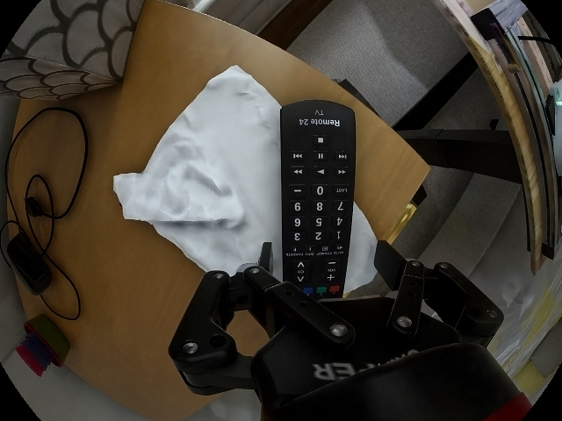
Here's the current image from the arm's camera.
The left/right gap between the gripper fingers and pixel <174, 246> measures 12.6 cm to the left.
Taken left-right from the claw, pixel <201, 58> is located 9.4 cm to the left.
Relative to where the gripper currently aims, pixel <162, 246> lies 13.9 cm to the left and 0.5 cm down.
In the camera picture, the jaws need to travel toward pixel <201, 58> by going up.
